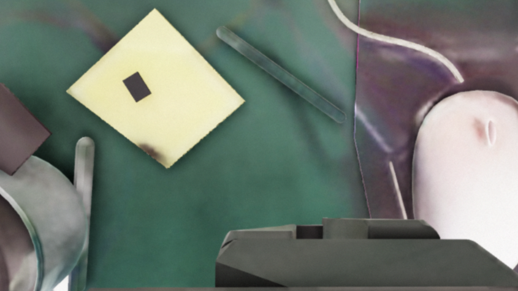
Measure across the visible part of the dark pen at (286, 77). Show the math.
Real size ≈ 9.3 cm
Endpoints: (217, 28), (345, 120)
Size in pixels = √((345 - 217)² + (120 - 28)²) = 158 px
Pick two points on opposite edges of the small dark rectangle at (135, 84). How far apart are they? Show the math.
Real size ≈ 1.5 cm
Endpoints: (130, 76), (143, 97)
Size in pixels = √((143 - 130)² + (97 - 76)²) = 25 px
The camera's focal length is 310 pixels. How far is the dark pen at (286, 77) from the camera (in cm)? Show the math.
Distance from the camera = focal length × real size / size in pixels = 310 × 9.3 / 158 = 18.2 cm
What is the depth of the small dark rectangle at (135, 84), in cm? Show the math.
Distance from the camera = focal length × real size / size in pixels = 310 × 1.5 / 25 = 18.6 cm
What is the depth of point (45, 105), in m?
0.194
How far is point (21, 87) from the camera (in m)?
0.192
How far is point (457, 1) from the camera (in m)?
0.181
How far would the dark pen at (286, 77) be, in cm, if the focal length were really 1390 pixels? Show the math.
Distance from the camera = focal length × real size / size in pixels = 1390 × 9.3 / 158 = 81.8 cm
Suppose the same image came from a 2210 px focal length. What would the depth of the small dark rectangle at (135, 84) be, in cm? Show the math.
Distance from the camera = focal length × real size / size in pixels = 2210 × 1.5 / 25 = 132.6 cm
